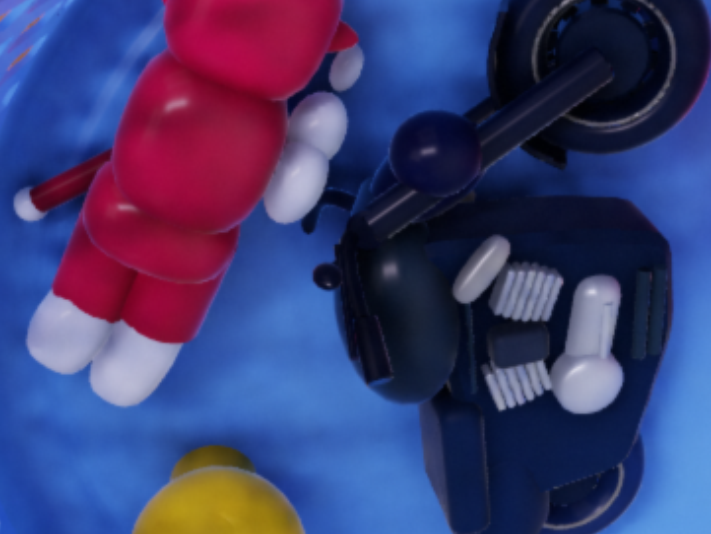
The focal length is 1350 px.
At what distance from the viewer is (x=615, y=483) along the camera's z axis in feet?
1.499

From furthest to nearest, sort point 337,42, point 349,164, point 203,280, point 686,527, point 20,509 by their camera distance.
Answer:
point 686,527
point 20,509
point 349,164
point 203,280
point 337,42

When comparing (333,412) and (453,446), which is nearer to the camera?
(453,446)

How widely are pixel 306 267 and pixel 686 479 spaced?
16.8 cm

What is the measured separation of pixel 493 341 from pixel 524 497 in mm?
66

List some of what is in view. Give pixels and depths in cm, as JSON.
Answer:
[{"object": "black toy motorcycle", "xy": [538, 446], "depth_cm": 43.6}]

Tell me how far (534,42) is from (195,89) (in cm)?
9.9

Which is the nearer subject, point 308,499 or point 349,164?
point 349,164

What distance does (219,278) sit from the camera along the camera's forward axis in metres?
0.401

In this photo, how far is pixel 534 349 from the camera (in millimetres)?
407

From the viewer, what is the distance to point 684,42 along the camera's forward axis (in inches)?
15.05

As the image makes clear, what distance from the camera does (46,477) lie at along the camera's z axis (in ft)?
1.507

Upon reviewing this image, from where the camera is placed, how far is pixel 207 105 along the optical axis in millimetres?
360

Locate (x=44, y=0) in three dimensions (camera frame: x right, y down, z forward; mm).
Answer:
(-67, -57, 294)

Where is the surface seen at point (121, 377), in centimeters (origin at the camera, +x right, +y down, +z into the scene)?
(-7.1, 3.3, 41.0)

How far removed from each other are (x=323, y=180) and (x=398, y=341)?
0.052 meters

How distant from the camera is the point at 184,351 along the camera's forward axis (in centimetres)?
44.3

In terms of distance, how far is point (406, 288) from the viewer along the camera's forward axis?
1.276 feet
